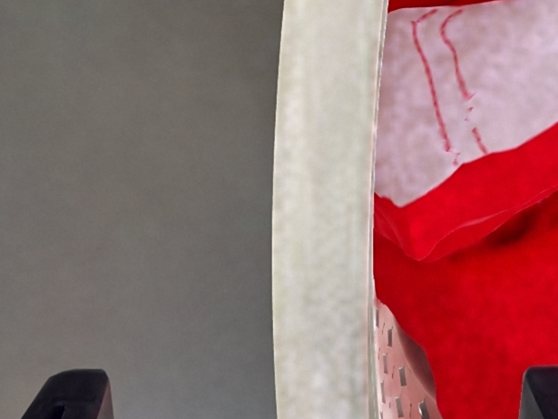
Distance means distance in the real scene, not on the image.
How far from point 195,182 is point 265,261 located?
2.8cm

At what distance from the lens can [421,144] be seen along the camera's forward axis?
0.166m

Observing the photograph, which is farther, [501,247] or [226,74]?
[226,74]

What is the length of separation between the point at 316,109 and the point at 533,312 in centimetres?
12.4

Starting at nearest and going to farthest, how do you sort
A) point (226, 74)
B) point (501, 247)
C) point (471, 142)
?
point (471, 142) < point (501, 247) < point (226, 74)

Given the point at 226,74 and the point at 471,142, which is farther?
the point at 226,74

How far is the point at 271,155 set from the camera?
270 mm

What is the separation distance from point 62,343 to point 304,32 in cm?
20.0

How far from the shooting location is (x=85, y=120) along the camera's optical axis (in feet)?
0.878

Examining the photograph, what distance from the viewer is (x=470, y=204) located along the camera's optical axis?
0.173m

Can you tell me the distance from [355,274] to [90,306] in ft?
0.621

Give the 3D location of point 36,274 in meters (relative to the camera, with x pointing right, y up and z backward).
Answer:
(-0.066, -0.017, -0.276)

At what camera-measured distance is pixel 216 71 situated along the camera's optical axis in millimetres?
265

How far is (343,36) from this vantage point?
0.097m

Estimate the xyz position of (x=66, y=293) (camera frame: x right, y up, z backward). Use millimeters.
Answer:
(-58, -23, -277)

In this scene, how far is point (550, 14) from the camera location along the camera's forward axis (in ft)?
0.501

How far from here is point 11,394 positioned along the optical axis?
283 millimetres

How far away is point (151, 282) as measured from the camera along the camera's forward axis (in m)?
0.276

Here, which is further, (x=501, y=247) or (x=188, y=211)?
(x=188, y=211)

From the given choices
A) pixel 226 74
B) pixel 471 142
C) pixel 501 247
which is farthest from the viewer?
pixel 226 74

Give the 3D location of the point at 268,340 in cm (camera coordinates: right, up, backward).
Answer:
(-0.3, -3.6, -28.0)

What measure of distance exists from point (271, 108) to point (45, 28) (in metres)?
0.061

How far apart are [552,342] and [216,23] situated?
116mm
